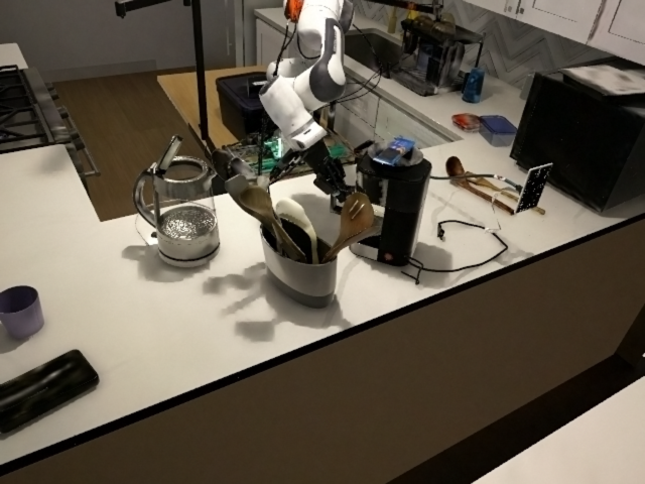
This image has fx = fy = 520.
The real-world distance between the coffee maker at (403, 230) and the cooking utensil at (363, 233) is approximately 27 centimeters.
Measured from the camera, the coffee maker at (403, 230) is 128 centimeters away.
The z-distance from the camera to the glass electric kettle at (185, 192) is 118 centimeters.
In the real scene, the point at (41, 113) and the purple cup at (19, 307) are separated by 109 centimeters, point to point.
